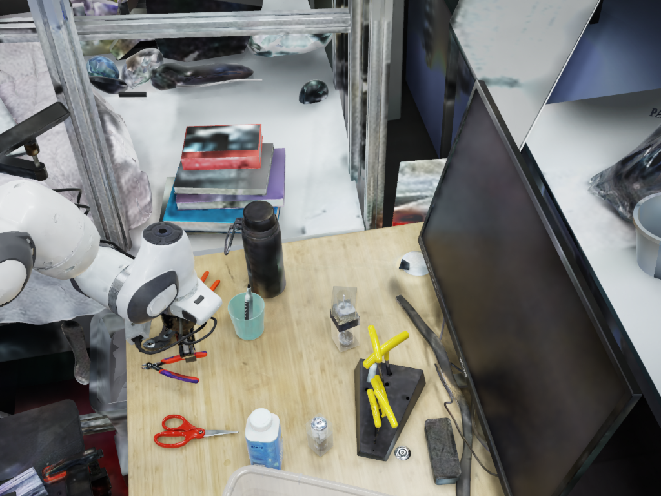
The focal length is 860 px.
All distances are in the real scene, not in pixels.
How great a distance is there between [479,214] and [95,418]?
58.92 inches

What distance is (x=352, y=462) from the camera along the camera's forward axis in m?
1.62

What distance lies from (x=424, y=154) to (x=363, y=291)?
1.62m

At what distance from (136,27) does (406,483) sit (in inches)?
44.87

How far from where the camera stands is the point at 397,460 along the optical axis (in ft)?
5.32

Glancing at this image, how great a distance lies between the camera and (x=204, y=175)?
209.5 centimetres

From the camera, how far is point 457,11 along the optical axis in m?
2.68

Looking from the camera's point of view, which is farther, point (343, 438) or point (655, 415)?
point (655, 415)

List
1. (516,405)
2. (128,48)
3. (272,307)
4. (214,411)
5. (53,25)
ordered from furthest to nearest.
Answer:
1. (128,48)
2. (272,307)
3. (214,411)
4. (53,25)
5. (516,405)

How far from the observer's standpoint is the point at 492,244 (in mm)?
1553

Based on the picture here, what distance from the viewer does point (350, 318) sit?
1.74m

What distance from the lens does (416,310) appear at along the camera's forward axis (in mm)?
1871

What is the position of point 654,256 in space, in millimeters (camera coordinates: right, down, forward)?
(699, 17, 1859)

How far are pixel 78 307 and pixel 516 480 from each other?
3.931 ft

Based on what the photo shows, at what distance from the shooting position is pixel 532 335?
1.40 m

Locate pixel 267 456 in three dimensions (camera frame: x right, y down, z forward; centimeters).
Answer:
(-11.4, 37.8, 156.2)

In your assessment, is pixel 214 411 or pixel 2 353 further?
pixel 2 353

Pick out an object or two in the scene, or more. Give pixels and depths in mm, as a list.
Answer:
- red book [242, 141]: 2118 mm
- grey book [239, 183]: 2071 mm
- black monitor [552, 377]: 1342 mm
- dark gray block [437, 456]: 1590 mm
- small cutting pliers [175, 375]: 1695 mm
